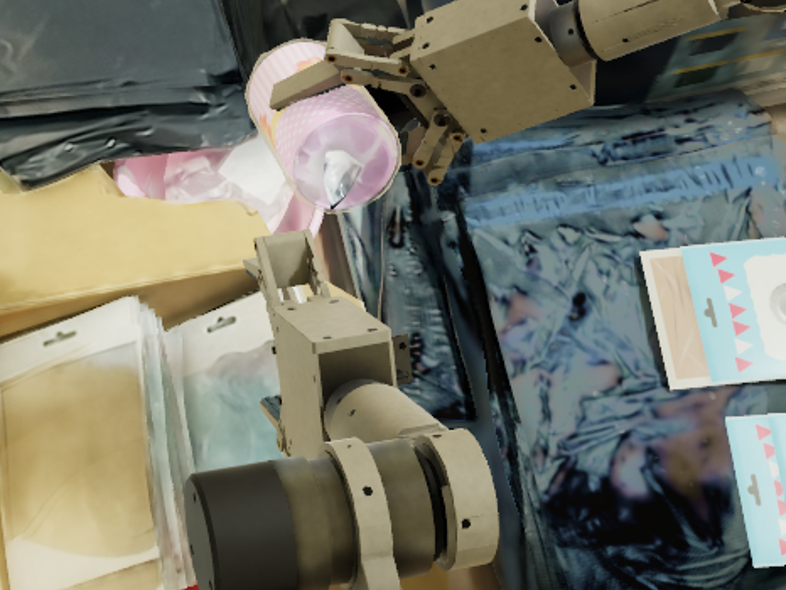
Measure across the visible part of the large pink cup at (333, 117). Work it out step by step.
Physical span ≈ 7.3 cm
Edge pixels: (273, 155), (370, 94)
Span in pixels = √((370 - 273)² + (155 - 94)²) = 115 px
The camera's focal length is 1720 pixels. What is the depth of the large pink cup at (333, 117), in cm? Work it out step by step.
Distance = focal length × physical span / span in pixels = 1720 × 7.3 / 115 = 109.2 cm
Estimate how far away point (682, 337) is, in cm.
144.1
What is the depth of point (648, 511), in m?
1.39
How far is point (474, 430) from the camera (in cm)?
144.6
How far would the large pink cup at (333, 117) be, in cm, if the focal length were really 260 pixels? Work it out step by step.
Distance = focal length × physical span / span in pixels = 260 × 7.3 / 115 = 16.5 cm
